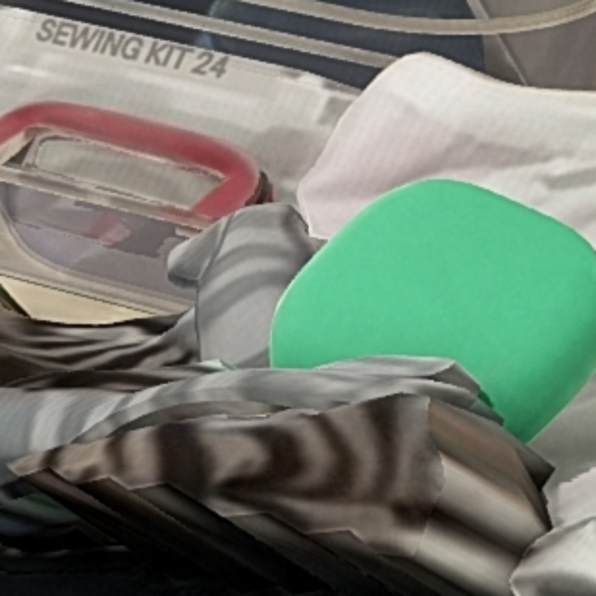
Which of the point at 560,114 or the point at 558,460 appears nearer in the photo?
the point at 558,460

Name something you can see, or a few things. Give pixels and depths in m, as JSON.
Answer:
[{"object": "tiger striped garment", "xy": [423, 496], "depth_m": 0.330}]

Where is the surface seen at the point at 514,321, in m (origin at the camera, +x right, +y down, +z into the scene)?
(0.030, 0.003, 0.387)

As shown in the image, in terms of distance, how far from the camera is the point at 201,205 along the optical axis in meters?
0.526

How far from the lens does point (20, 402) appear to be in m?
0.354

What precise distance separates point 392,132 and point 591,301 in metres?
0.083

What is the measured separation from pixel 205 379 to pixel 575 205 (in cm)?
12.9

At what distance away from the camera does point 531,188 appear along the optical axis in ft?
1.491

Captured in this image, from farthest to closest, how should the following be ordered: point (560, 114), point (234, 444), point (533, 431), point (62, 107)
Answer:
point (62, 107), point (560, 114), point (533, 431), point (234, 444)

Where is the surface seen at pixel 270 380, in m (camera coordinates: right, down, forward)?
(-0.003, 0.010, 0.338)

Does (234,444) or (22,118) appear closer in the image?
(234,444)

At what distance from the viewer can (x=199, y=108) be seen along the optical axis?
0.552 metres

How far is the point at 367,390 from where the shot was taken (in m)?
0.344

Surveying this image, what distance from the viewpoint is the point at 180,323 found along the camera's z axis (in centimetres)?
48.2

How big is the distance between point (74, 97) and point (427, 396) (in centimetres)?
23.6

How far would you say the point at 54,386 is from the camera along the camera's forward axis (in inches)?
14.68

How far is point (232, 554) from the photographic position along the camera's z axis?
0.333 m

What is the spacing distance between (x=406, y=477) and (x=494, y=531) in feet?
0.058
